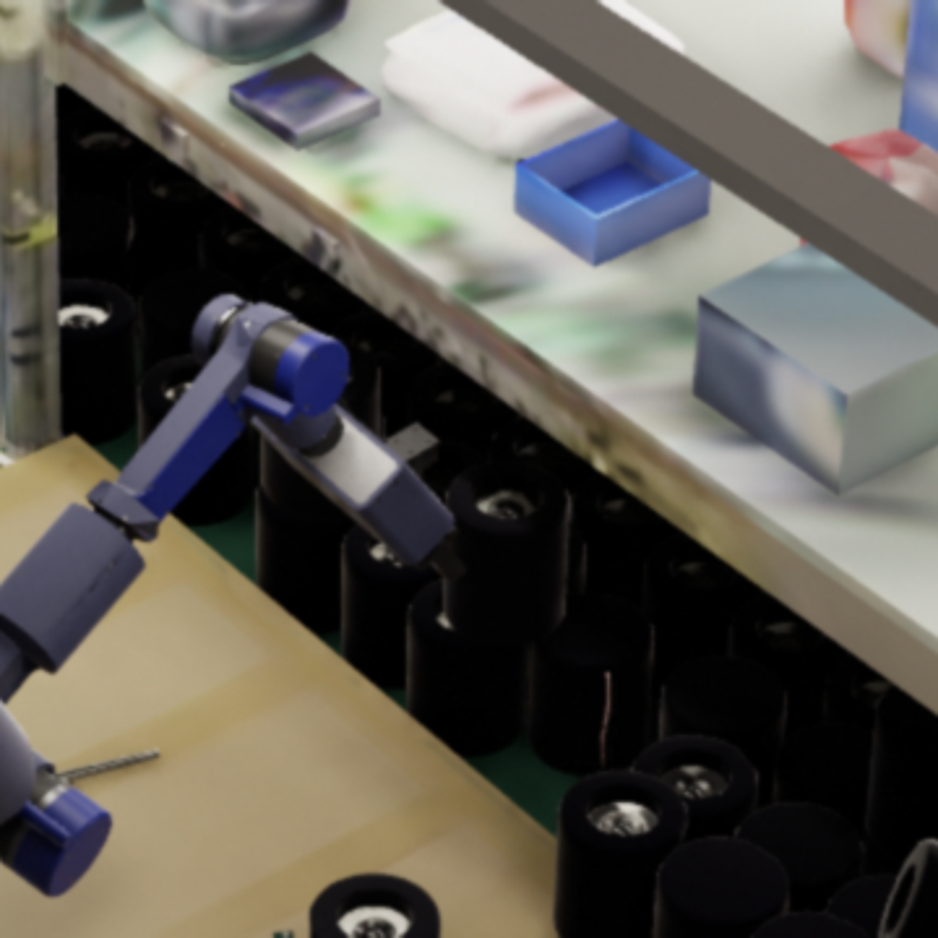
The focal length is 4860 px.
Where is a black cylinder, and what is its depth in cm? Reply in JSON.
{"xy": [595, 634], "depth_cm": 350.1}
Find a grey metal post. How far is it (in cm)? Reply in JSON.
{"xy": [24, 82], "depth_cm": 359.9}
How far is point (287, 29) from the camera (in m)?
3.53
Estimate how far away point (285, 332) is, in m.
3.15
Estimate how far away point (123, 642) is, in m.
3.61
